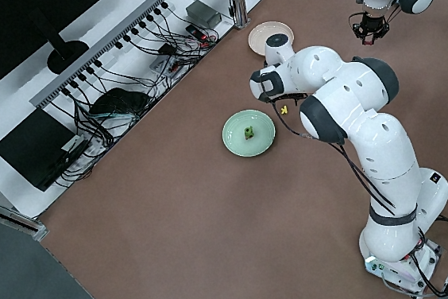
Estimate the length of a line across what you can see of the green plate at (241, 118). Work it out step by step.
Actual size ≈ 19.8 cm
Opposite edges: (222, 133), (274, 133)
Apparent size = 274 - 222 = 52 px
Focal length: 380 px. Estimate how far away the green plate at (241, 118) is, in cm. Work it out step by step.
Distance = focal length × actual size / apparent size = 380 × 19.8 / 52 = 144.7 cm
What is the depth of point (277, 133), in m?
1.44
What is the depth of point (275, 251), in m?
1.22
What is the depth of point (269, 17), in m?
1.77
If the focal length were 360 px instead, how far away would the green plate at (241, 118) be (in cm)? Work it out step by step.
Distance = focal length × actual size / apparent size = 360 × 19.8 / 52 = 137.1 cm
